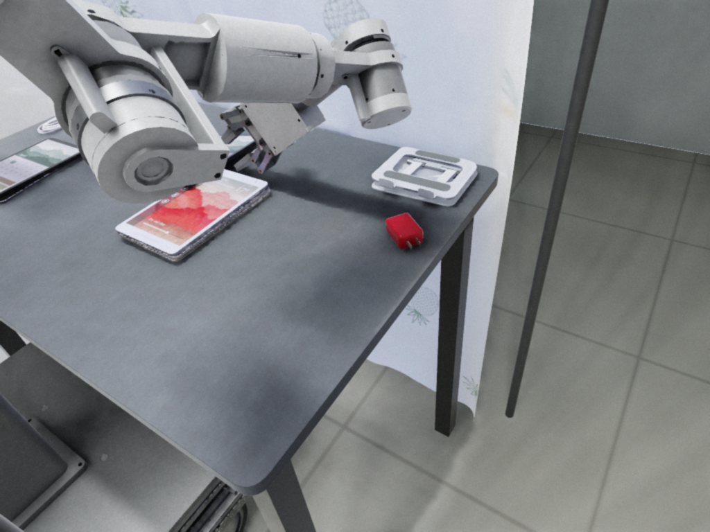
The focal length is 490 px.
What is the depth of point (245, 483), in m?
0.425
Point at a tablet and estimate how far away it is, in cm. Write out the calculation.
Position in the image: (187, 207)
Opposite edges: (142, 243), (247, 176)
Size in the image = sqrt((247 - 142)^2 + (243 - 176)^2) = 125 px
True size ≈ 19.9 cm
Distance from the camera = focal length * true size / size in the image = 490 * 19.9 / 125 = 78.0 cm
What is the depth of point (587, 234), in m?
1.790
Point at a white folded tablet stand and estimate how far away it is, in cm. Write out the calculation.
Position in the image: (424, 175)
Opposite edges: (380, 166), (468, 185)
Size in the image = sqrt((468 - 380)^2 + (185 - 166)^2) = 90 px
True size ≈ 14.4 cm
Distance from the camera = focal length * true size / size in the image = 490 * 14.4 / 90 = 78.4 cm
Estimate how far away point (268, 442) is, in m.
0.452
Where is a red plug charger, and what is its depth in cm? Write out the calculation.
Position in the image: (399, 224)
Opposite edges: (393, 216), (415, 245)
Size in the image = sqrt((415 - 393)^2 + (245 - 216)^2) = 36 px
True size ≈ 5.1 cm
Distance from the camera = focal length * true size / size in the image = 490 * 5.1 / 36 = 69.4 cm
